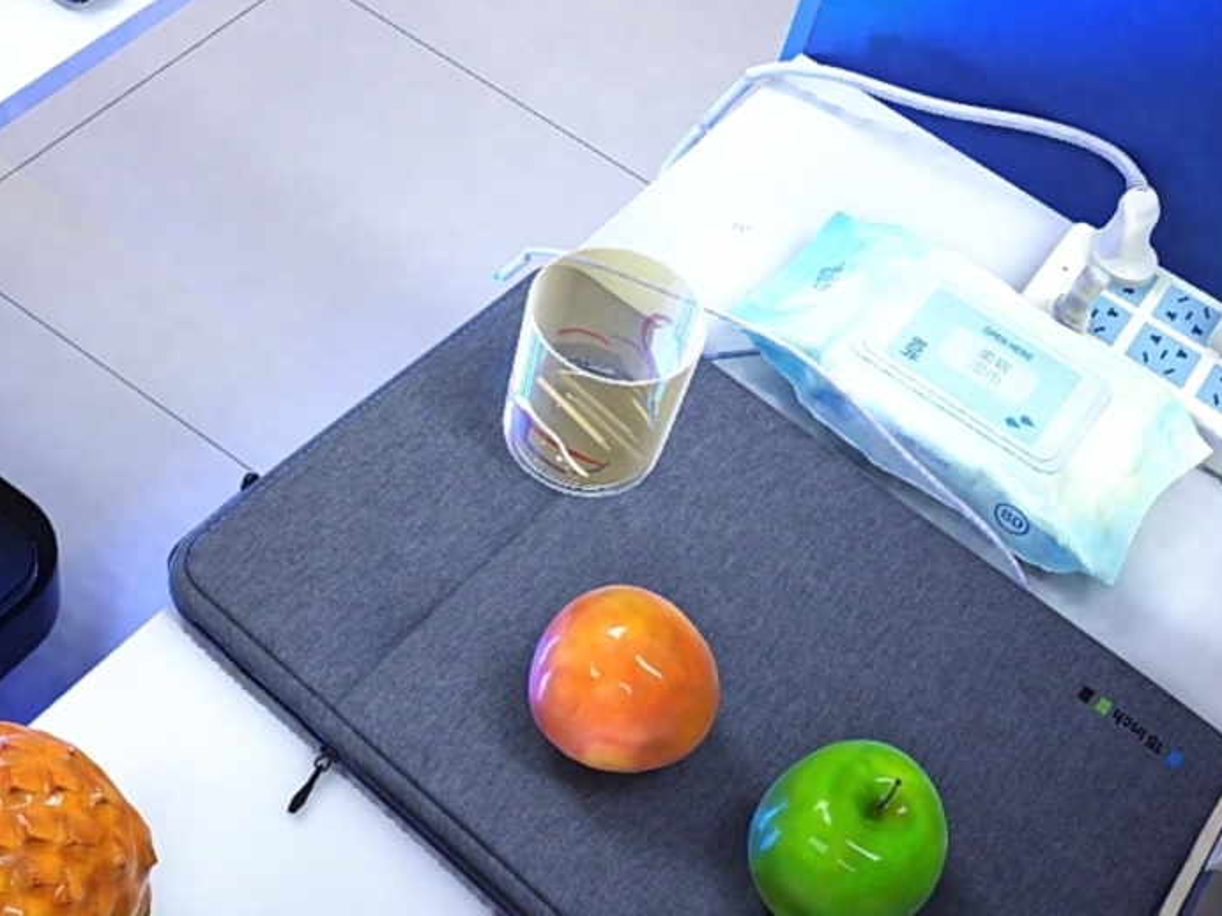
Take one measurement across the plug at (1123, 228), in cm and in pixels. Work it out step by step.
True size: about 5.0 cm
Opposite edges: (1121, 288), (1125, 192)
Apparent size = sqrt((1125 - 1121)^2 + (288 - 192)^2) = 96 px
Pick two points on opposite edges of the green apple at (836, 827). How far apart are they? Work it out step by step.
True size: about 7.5 cm
Opposite edges: (749, 827), (946, 827)
Apparent size = 946 - 749 = 197 px
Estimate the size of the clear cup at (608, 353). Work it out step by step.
True size: about 11.3 cm
Opposite edges: (577, 495), (632, 249)
Apparent size = sqrt((632 - 577)^2 + (495 - 249)^2) = 252 px
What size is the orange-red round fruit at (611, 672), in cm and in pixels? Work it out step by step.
True size: about 7.5 cm
Opposite edges: (556, 617), (690, 751)
Apparent size = sqrt((690 - 556)^2 + (751 - 617)^2) = 190 px
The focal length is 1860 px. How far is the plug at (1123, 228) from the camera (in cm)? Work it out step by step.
Distance = focal length * true size / apparent size = 1860 * 5.0 / 96 = 96.9 cm
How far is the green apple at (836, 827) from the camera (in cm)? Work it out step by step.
Distance = focal length * true size / apparent size = 1860 * 7.5 / 197 = 70.8 cm
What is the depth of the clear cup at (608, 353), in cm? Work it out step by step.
Distance = focal length * true size / apparent size = 1860 * 11.3 / 252 = 83.4 cm
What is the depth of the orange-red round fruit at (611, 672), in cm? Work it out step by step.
Distance = focal length * true size / apparent size = 1860 * 7.5 / 190 = 73.4 cm
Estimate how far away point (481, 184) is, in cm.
203.4
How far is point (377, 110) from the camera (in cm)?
207.5
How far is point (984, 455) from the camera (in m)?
0.881
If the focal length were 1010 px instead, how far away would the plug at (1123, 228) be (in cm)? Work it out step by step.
Distance = focal length * true size / apparent size = 1010 * 5.0 / 96 = 52.6 cm
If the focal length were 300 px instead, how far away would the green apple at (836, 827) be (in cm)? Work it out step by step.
Distance = focal length * true size / apparent size = 300 * 7.5 / 197 = 11.4 cm
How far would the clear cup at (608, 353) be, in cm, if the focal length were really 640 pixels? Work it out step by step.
Distance = focal length * true size / apparent size = 640 * 11.3 / 252 = 28.7 cm
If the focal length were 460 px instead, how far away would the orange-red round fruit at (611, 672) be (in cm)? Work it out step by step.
Distance = focal length * true size / apparent size = 460 * 7.5 / 190 = 18.2 cm
